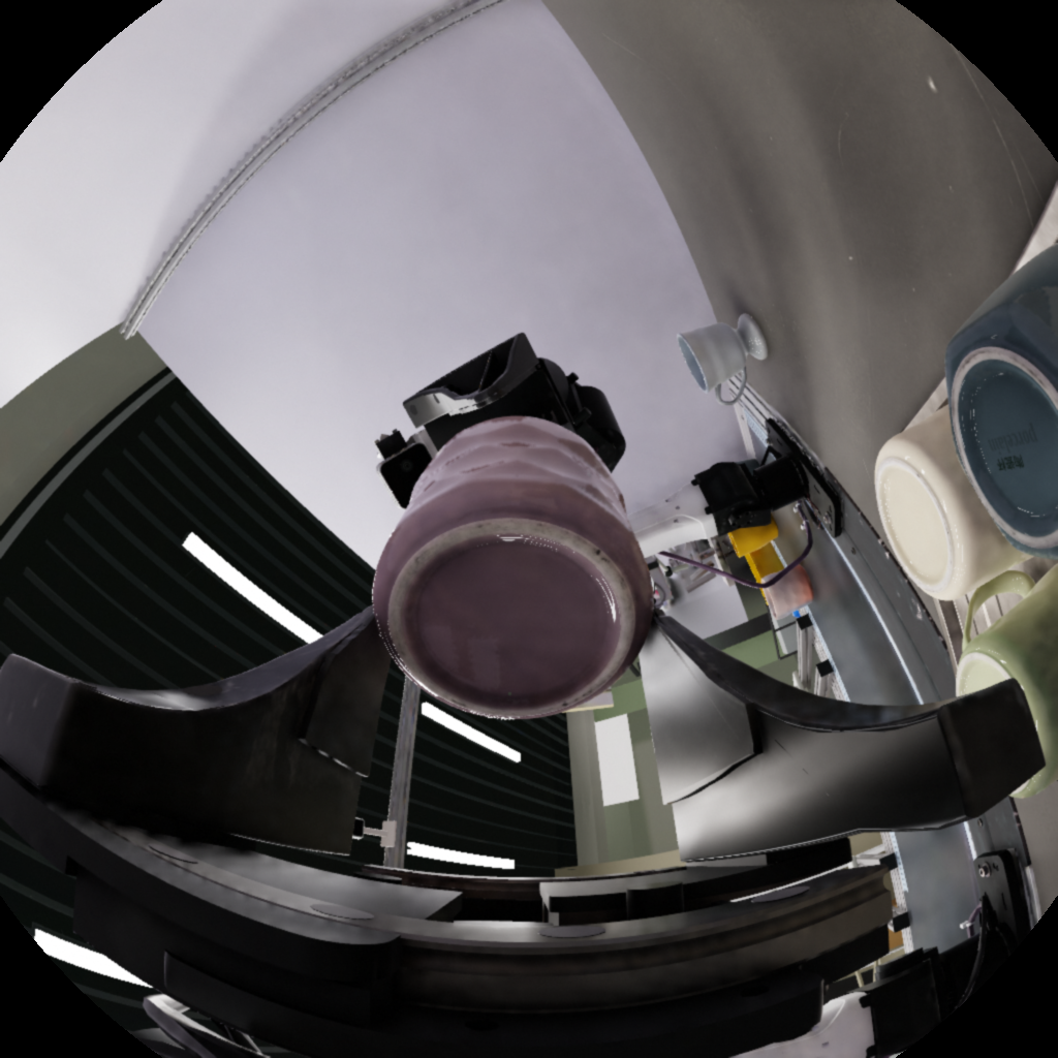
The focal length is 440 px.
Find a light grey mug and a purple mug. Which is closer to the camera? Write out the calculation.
Light grey mug: at (720, 341), depth ≈ 46.9 cm
Purple mug: at (563, 578), depth ≈ 11.6 cm
Depths: 11.6 < 46.9
Answer: purple mug
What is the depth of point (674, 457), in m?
0.888
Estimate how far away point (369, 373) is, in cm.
73.6
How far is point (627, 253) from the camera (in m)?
0.604
